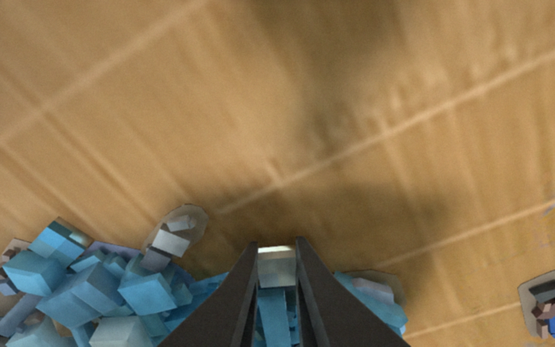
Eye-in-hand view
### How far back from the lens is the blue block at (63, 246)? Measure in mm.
107mm

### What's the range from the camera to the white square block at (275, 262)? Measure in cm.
10.7cm

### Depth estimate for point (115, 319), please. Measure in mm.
114mm

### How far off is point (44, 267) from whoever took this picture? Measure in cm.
10.7cm

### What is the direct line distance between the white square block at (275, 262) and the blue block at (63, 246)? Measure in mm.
80mm

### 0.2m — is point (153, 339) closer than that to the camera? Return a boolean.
true

